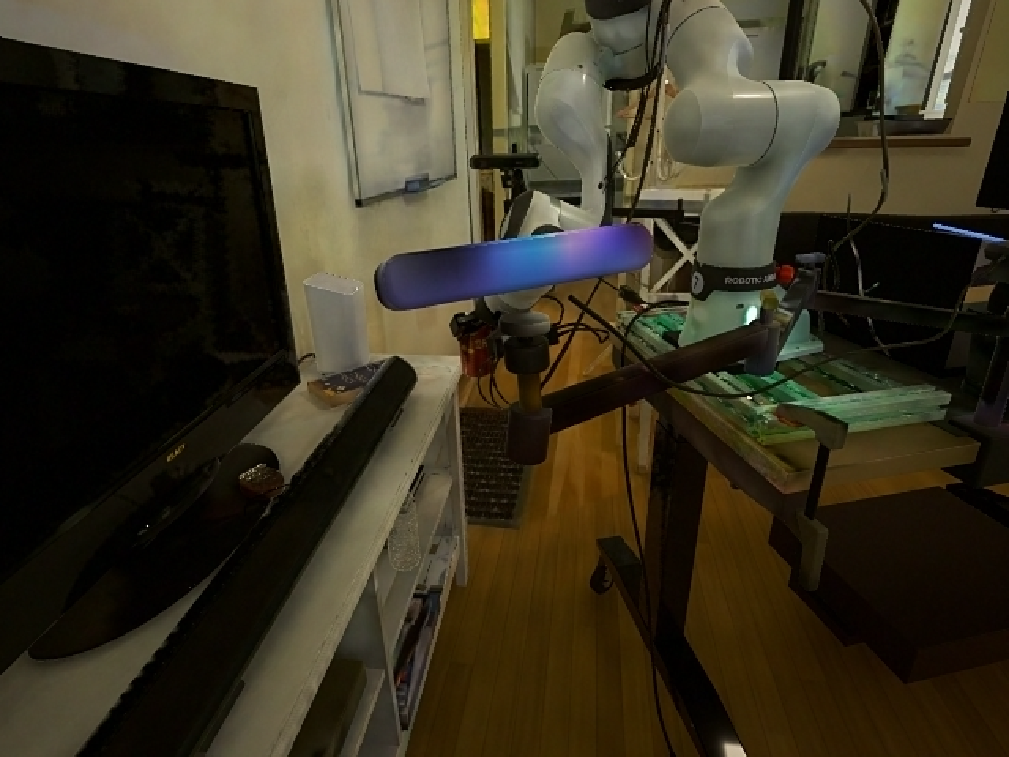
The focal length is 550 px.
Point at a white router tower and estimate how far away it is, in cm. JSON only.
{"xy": [336, 314], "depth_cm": 115.5}
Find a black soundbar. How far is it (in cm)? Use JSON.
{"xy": [160, 719], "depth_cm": 42.8}
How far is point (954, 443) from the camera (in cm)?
69.8
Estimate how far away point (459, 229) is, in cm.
293.5
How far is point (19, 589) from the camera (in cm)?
50.2
